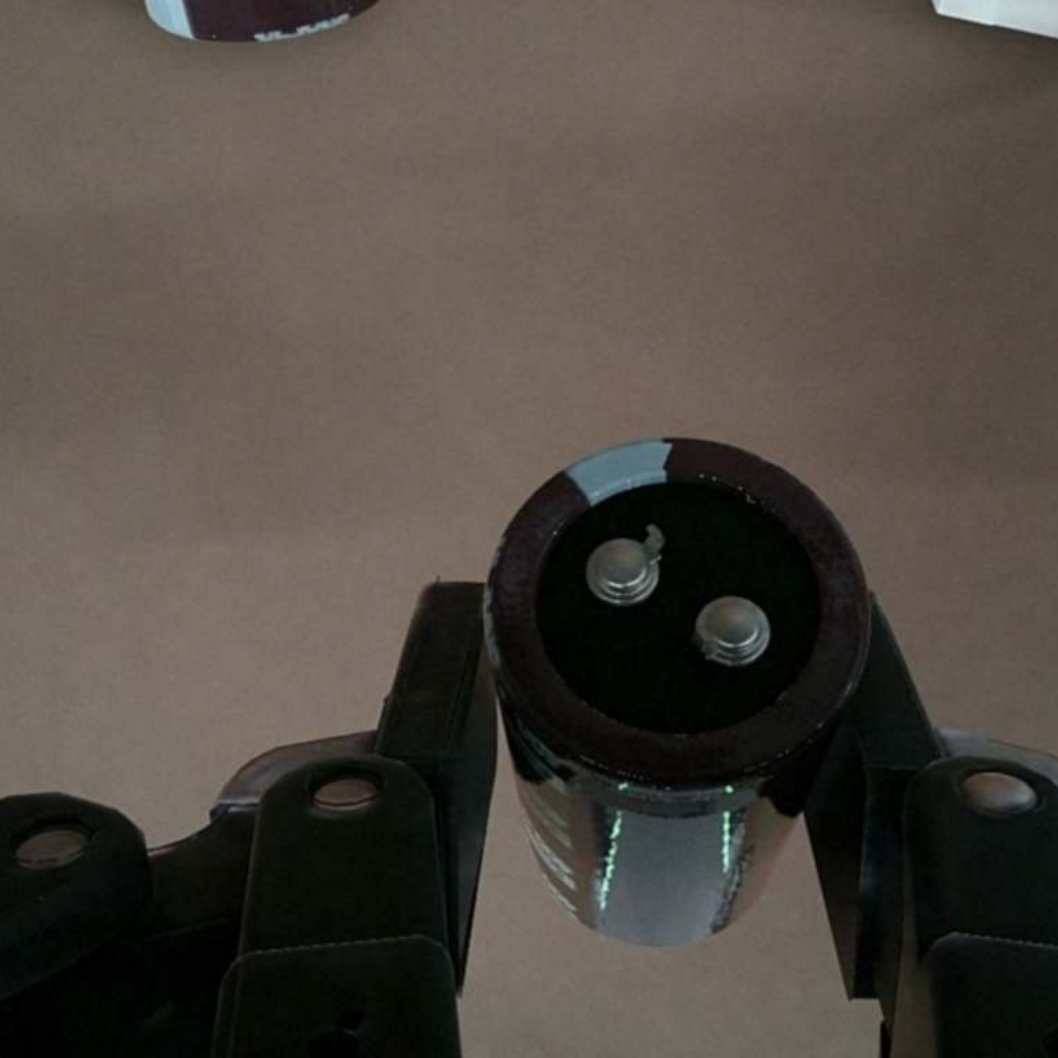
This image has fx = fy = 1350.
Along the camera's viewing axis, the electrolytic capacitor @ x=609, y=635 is 4.1 inches out.
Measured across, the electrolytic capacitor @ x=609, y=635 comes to 1.1 inches.
